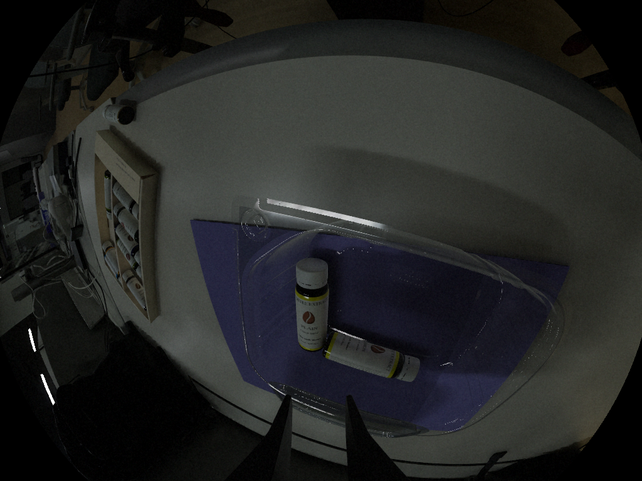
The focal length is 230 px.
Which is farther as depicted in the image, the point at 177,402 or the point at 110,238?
the point at 177,402

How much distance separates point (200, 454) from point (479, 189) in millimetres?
760

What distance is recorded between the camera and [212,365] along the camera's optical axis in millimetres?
330

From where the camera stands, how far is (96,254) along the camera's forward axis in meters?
0.420

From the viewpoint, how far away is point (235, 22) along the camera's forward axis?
0.704 metres

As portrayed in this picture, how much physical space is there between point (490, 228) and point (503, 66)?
10.3 centimetres

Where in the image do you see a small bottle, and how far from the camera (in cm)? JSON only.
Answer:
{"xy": [316, 340], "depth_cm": 16.6}

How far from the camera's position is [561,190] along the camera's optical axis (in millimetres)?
87

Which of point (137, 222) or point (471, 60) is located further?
point (137, 222)

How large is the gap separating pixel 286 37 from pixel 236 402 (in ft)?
1.857

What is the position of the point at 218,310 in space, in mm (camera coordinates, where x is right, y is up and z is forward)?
(-118, -80, 240)

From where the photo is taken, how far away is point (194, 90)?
0.488 feet

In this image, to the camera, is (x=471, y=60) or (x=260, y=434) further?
(x=260, y=434)

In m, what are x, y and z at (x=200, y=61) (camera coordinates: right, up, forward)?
(-0.106, 0.157, 0.140)

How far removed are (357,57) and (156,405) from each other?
0.705 metres

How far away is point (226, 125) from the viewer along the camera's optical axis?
152mm

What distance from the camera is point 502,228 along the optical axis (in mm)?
114

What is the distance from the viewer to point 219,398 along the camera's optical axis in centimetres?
41.2
